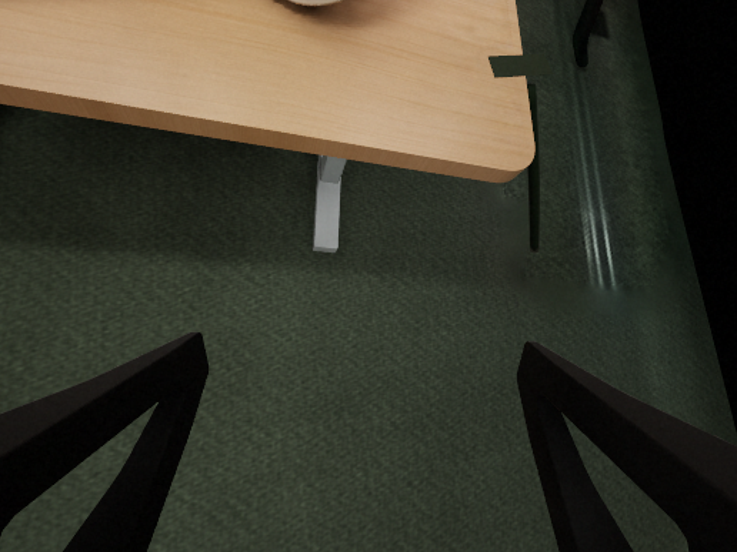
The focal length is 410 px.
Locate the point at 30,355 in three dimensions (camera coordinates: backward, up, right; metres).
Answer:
(-0.694, -0.128, -0.547)

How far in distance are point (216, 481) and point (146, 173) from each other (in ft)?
1.932

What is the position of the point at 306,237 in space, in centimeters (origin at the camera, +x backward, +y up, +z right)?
(-86.3, 8.3, -12.9)

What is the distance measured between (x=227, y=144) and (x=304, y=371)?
505 mm

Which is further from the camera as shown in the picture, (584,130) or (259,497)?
(584,130)

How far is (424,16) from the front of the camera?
29.8 centimetres

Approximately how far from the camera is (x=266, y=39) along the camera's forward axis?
257 mm

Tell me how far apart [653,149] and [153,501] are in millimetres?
1536

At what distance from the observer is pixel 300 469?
2.438ft

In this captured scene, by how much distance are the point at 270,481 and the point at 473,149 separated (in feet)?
2.222

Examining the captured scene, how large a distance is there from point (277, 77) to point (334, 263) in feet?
2.032

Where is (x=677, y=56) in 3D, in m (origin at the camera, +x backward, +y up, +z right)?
(-0.999, 0.572, 0.804)

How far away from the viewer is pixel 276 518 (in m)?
0.714

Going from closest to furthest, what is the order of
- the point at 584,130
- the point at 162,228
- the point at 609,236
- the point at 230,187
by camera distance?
1. the point at 162,228
2. the point at 230,187
3. the point at 609,236
4. the point at 584,130

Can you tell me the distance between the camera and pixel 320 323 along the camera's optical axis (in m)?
0.822

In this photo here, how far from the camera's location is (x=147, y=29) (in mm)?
239

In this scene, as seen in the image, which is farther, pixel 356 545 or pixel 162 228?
pixel 162 228

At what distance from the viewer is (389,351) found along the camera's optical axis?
33.08 inches

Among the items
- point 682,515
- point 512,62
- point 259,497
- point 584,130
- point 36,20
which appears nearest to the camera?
point 682,515

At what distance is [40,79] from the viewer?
0.709ft

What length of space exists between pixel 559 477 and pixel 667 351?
118.5 cm

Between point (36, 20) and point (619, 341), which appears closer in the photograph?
point (36, 20)

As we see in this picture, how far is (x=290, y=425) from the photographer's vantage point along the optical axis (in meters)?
0.758
